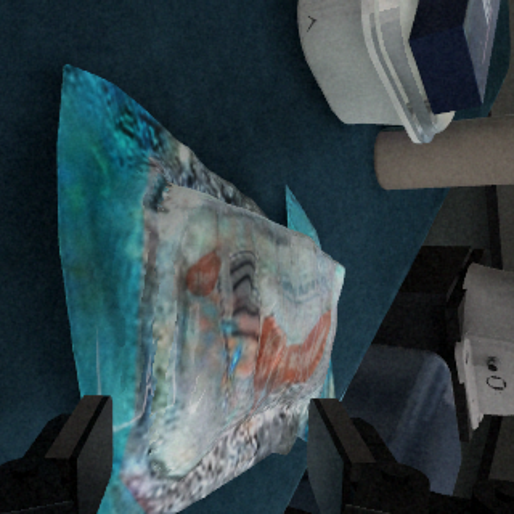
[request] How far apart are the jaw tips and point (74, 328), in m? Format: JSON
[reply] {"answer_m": 0.07}
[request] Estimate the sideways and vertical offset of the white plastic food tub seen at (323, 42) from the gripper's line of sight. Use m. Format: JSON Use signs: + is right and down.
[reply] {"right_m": 0.07, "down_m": -0.15}
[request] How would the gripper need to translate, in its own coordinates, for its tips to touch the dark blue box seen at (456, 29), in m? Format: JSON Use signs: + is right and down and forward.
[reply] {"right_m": 0.12, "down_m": -0.14, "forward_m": 0.16}
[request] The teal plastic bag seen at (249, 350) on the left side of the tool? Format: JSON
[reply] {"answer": false}
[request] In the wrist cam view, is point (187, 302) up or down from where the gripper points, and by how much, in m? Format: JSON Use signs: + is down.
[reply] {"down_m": -0.02}
